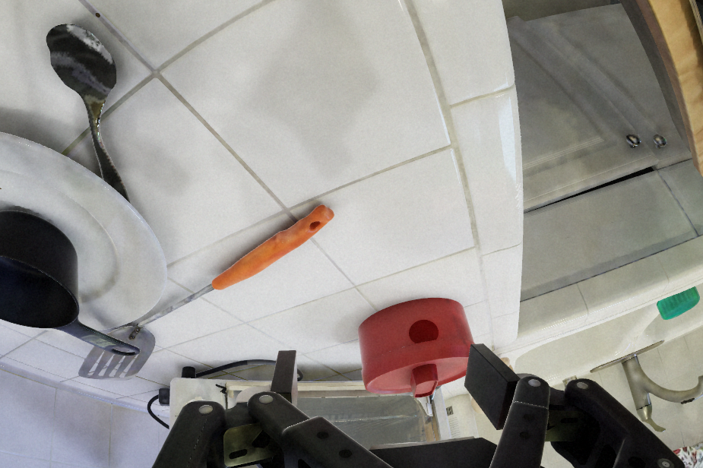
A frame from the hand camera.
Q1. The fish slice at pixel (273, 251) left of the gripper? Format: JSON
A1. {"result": true}

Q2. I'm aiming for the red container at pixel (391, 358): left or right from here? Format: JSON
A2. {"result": "right"}

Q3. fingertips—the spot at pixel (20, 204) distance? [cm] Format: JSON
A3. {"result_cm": 21.4}

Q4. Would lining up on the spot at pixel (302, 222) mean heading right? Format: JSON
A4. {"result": false}

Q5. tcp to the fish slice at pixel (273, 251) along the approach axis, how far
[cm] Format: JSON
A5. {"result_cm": 7.4}

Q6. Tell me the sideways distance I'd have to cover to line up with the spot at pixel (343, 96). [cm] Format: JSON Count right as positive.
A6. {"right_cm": -1.7}

